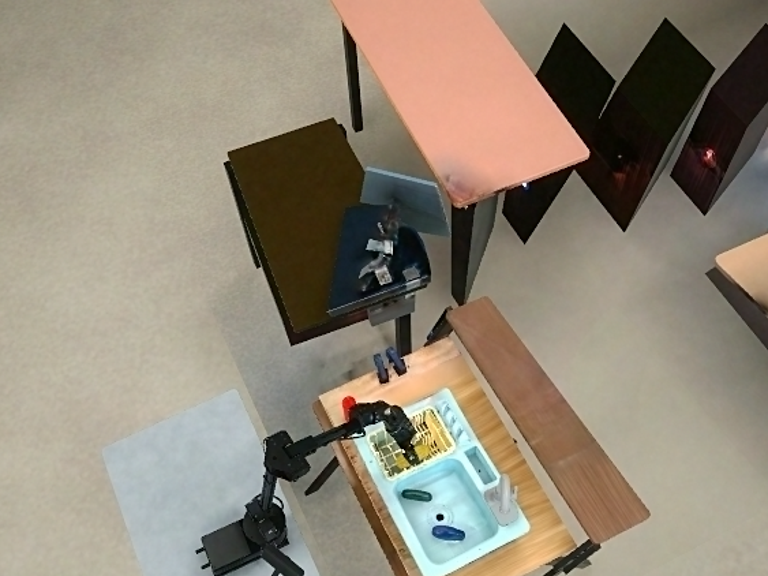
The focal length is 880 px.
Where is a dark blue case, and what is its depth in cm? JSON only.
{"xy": [360, 292], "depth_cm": 246.9}
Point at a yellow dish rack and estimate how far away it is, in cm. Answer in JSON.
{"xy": [441, 440], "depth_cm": 208.9}
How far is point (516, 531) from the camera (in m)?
1.972
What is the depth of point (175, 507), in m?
2.167
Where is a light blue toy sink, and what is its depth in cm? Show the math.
Pixel: (463, 489)
Edge pixels: (387, 510), (489, 458)
Size in the image = √((489 - 387)² + (510 - 458)²) = 114 px
True size ≈ 26.7 cm
Depth = focal length · true size / size in the image = 880 · 26.7 / 114 = 206.1 cm
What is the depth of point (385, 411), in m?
1.966
